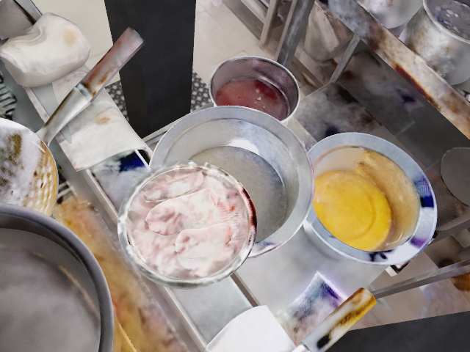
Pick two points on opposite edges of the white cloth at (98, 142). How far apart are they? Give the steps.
True span ≈ 10.4 cm
Endpoints: (71, 163), (127, 121)
Span in pixels = √((127 - 71)² + (163 - 121)²) = 70 px
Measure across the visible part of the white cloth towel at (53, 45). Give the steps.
True span ≈ 12.1 cm
Endpoints: (11, 75), (79, 28)
Span in pixels = √((79 - 11)² + (75 - 28)²) = 83 px
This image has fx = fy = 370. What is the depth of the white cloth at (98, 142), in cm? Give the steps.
Depth = focal length × true span / span in pixels = 370 × 10.4 / 70 = 55.0 cm
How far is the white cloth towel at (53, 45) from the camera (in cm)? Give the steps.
Depth = focal length × true span / span in pixels = 370 × 12.1 / 83 = 53.9 cm
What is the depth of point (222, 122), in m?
0.720
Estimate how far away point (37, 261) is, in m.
0.346
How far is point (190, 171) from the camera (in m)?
0.496
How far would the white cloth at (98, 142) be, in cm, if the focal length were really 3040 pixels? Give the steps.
Depth = focal length × true span / span in pixels = 3040 × 10.4 / 70 = 451.7 cm
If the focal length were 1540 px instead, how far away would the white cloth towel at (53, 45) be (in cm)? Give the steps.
Depth = focal length × true span / span in pixels = 1540 × 12.1 / 83 = 224.5 cm
